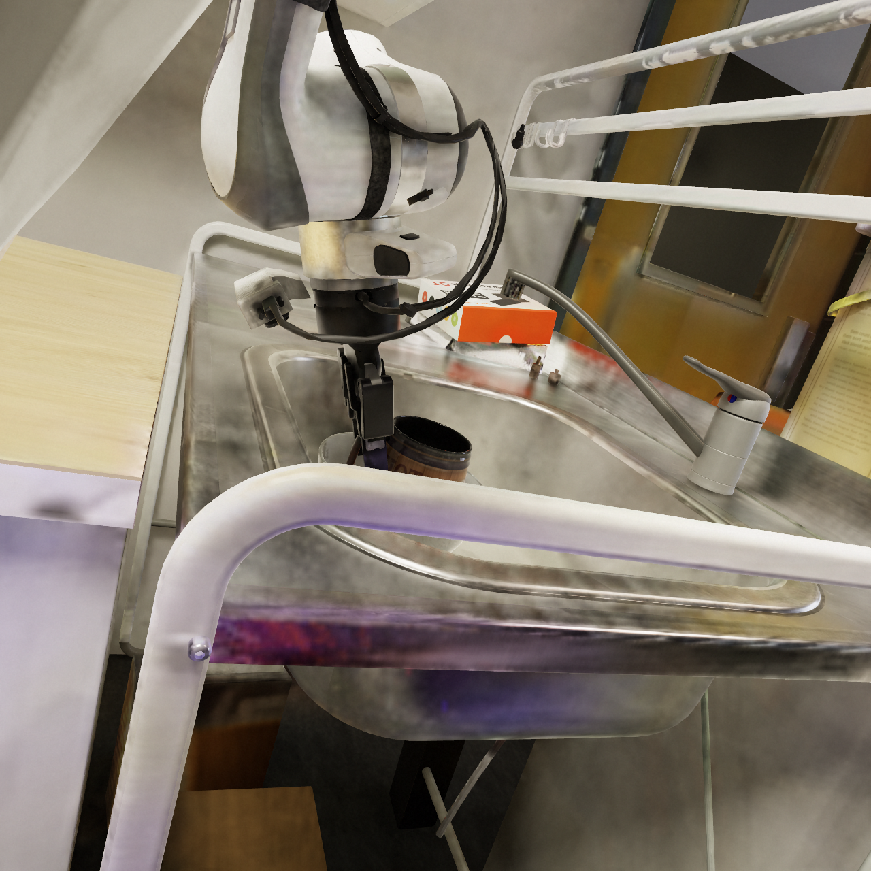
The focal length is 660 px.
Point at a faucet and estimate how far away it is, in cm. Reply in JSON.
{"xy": [693, 441], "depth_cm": 64.3}
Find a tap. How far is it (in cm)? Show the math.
Location: (729, 461)
Edge pixels: (708, 489), (746, 400)
Apparent span = sqrt((746 - 708)**2 + (489 - 400)**2) = 97 px
Physical span ~ 9.1 cm
Depth = focal length * physical span / apparent span = 660 * 9.1 / 97 = 61.9 cm
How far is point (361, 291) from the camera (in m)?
0.550
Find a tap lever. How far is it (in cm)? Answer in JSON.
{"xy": [743, 392], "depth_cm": 60.6}
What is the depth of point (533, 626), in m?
0.300
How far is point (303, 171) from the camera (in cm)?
40.5
